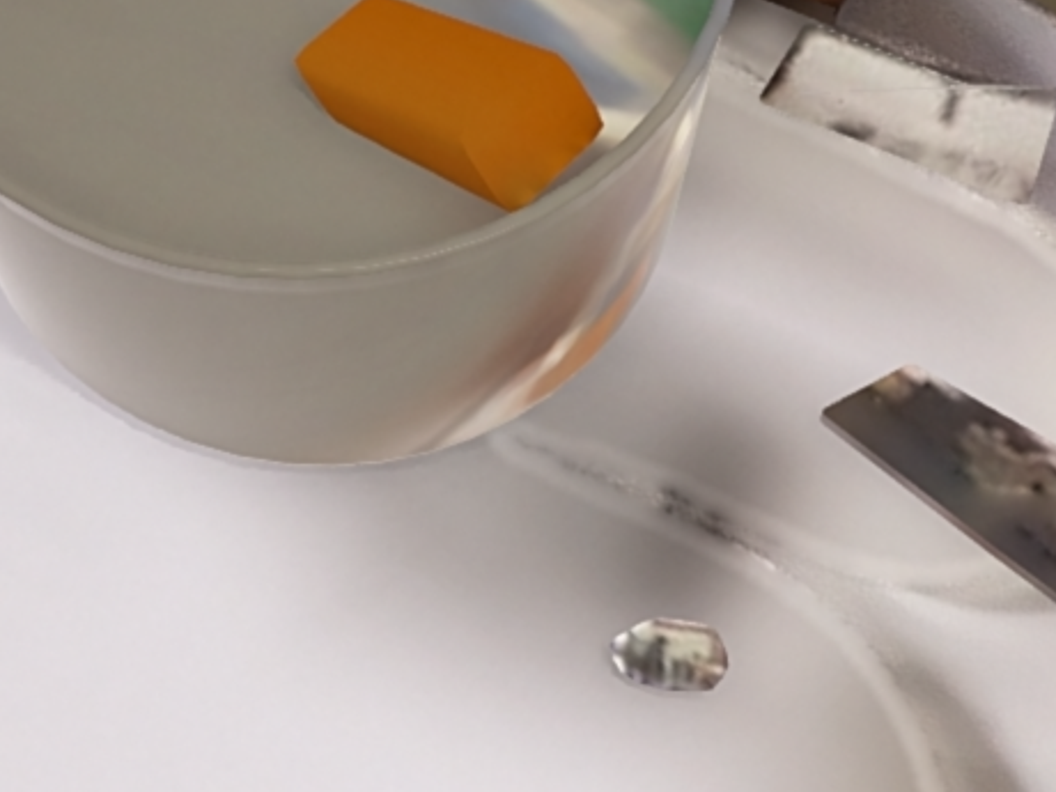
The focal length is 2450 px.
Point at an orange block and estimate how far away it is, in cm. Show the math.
Position in the image: (412, 102)
Opposite edges: (326, 29), (578, 155)
Apparent size = sqrt((578 - 326)^2 + (155 - 29)^2) = 282 px
True size ≈ 3.6 cm
Distance from the camera = focal length * true size / apparent size = 2450 * 3.6 / 282 = 31.3 cm
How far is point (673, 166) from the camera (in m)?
0.332
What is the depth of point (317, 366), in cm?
31.9
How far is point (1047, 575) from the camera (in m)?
0.364
